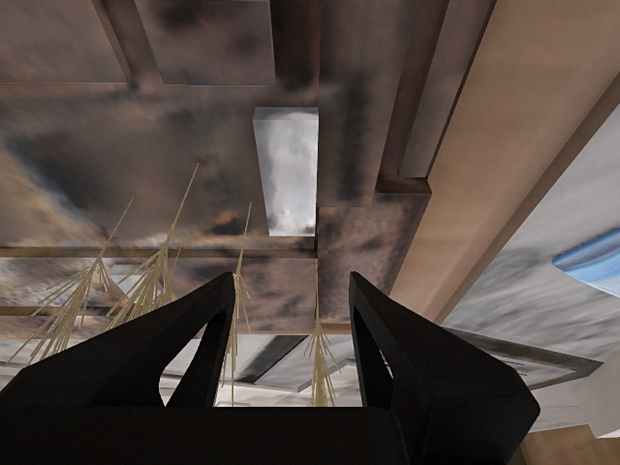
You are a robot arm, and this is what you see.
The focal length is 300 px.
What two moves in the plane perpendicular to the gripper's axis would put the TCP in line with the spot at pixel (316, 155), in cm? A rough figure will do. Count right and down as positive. [1, -5]
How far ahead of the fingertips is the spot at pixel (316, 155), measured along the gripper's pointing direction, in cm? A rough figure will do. 4
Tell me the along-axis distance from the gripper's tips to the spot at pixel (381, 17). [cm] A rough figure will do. 3
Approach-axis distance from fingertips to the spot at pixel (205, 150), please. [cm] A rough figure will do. 5
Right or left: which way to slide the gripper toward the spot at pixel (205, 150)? left
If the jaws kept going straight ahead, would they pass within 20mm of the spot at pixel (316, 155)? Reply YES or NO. NO.
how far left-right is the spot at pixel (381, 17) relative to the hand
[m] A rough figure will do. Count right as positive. 0.03
